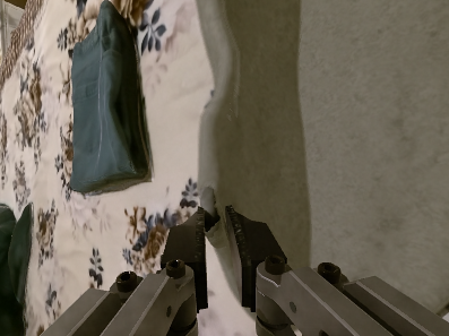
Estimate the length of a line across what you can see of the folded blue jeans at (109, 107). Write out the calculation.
True size: about 33.1 cm
Endpoints: (109, 1), (109, 186)
Size in the image = 186 - 1 = 185 px
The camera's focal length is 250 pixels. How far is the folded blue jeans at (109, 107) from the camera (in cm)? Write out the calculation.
Distance = focal length * true size / size in the image = 250 * 33.1 / 185 = 44.7 cm
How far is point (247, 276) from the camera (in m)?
0.08
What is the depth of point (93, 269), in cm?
58.1
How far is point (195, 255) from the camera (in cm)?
7.7
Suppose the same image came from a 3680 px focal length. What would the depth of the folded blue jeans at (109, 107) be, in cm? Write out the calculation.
Distance = focal length * true size / size in the image = 3680 * 33.1 / 185 = 658.4 cm
